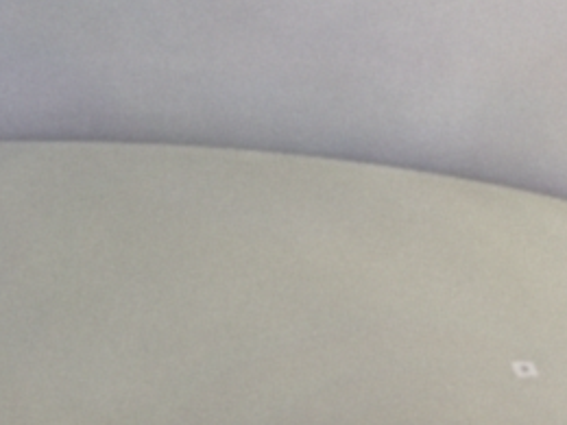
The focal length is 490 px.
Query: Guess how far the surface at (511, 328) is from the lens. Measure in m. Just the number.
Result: 0.310
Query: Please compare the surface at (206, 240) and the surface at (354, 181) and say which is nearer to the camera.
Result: surface at (206, 240)
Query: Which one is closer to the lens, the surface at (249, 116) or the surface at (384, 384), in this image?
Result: surface at (384, 384)
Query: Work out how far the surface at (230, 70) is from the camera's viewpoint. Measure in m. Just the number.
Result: 0.413
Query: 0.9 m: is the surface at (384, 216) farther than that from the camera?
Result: No.
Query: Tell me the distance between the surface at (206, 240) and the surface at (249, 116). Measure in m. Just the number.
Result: 0.157
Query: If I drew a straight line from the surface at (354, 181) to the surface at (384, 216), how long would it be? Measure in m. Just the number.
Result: 0.055
